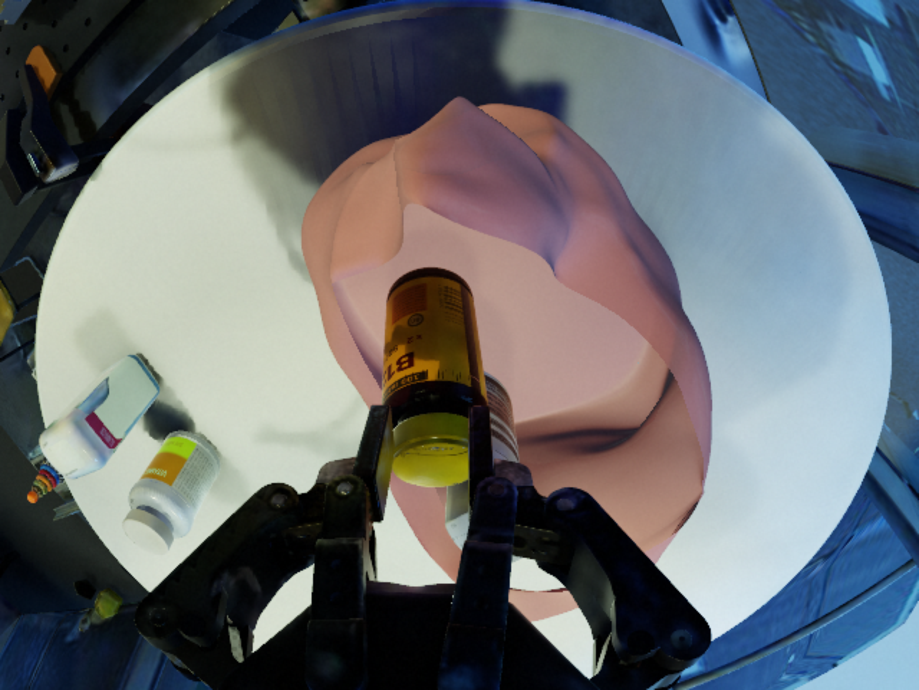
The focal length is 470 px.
the white pill bottle near [160, 493] L/R of the gripper ... left
sideways and up-down gripper shift to the surface at [158, 482] (inches) ... 8.1 left, 4.5 down
the white pill bottle near [160, 493] depth from viewpoint (inches) ... 10.7
sideways move to the surface at [840, 243] (inches) ... 11.0 right
the surface at [223, 74] left or right of hand ... left
